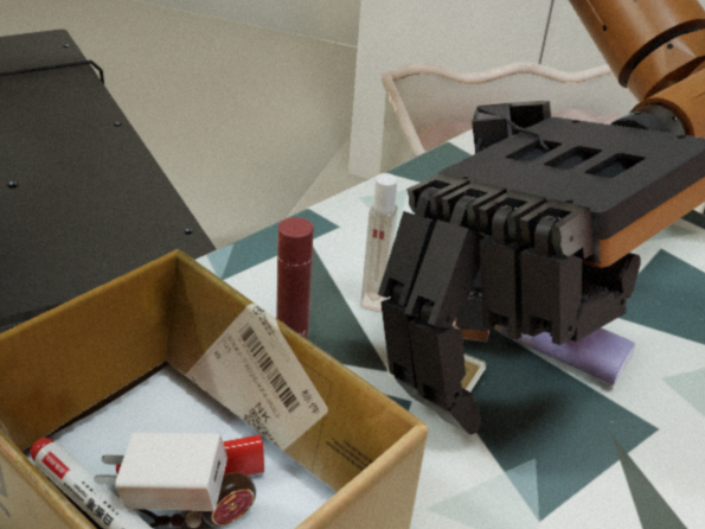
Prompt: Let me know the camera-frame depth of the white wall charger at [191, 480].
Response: 439 millimeters

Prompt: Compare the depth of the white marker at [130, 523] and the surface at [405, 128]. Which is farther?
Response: The surface at [405, 128]

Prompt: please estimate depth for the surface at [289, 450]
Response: 502 millimeters

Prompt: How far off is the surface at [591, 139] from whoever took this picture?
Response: 556 millimeters

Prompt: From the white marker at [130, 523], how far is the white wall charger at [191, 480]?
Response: 41 millimeters

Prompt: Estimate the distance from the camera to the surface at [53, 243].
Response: 846 millimeters

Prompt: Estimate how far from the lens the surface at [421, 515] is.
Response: 510 millimeters

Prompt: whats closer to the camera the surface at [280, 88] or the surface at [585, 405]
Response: The surface at [585, 405]

